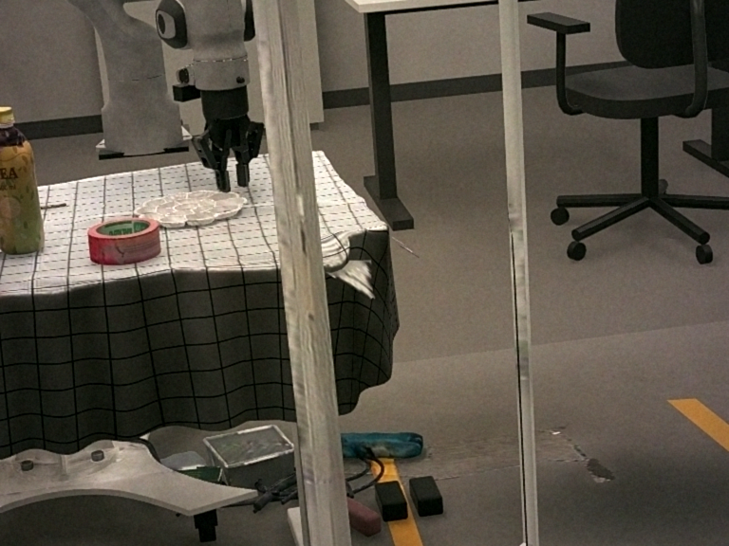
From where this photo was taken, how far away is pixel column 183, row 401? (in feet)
6.8
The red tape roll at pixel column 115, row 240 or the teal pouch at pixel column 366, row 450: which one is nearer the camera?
red tape roll
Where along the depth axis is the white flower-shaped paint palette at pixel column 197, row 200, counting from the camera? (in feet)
7.7
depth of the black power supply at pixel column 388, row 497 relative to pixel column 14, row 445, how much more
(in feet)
2.5
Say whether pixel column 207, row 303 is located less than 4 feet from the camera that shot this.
No
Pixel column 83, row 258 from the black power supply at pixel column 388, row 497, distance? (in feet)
3.1
